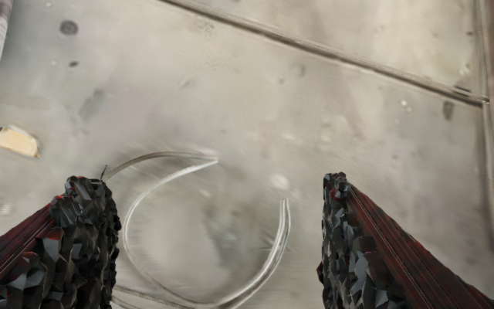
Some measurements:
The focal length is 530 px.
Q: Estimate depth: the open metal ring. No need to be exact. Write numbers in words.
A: Twenty centimetres.
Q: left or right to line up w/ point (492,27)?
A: Right.
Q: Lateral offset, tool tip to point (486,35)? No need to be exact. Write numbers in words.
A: Thirteen centimetres to the right.
